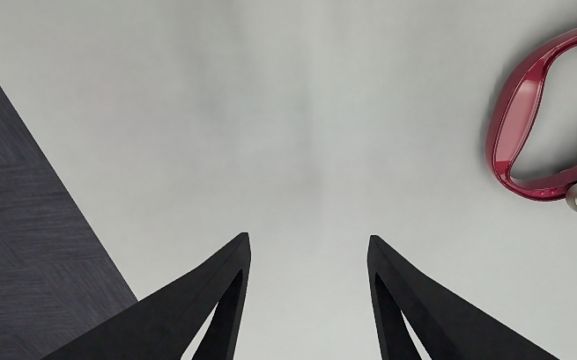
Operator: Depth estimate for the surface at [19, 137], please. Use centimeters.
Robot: About 104.2 centimeters from the camera.
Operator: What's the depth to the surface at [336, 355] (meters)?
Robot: About 0.304 meters.
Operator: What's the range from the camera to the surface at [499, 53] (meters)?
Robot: Close to 0.152 meters.
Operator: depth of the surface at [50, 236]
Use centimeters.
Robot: The depth is 126.5 centimeters.
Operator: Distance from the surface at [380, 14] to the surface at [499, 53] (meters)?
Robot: Close to 0.071 meters.
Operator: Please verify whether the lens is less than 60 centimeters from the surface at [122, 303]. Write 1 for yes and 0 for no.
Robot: 0
